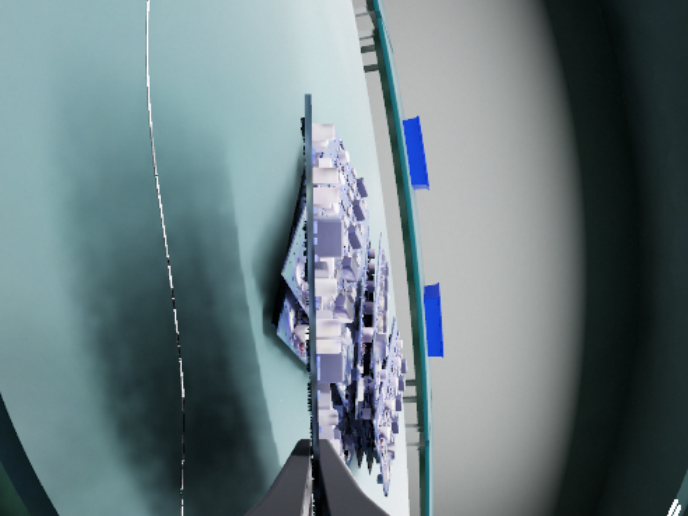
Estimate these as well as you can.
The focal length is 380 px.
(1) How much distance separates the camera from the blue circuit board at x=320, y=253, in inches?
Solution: 4.0 in
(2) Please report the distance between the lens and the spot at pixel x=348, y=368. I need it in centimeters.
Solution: 25.4 cm
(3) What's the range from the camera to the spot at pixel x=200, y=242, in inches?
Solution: 6.1 in
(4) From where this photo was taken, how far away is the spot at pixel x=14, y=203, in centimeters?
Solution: 7.0 cm
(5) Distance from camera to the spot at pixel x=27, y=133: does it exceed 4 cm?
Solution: yes
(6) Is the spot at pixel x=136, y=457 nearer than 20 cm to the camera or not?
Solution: yes
